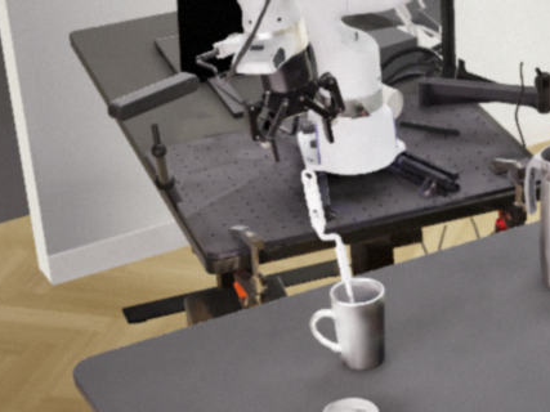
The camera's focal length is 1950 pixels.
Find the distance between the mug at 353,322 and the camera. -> 9.8 ft
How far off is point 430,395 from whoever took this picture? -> 9.7 ft
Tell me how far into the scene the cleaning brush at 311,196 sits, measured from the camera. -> 9.6 ft
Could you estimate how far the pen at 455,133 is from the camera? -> 12.0 ft
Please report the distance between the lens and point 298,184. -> 11.6 ft
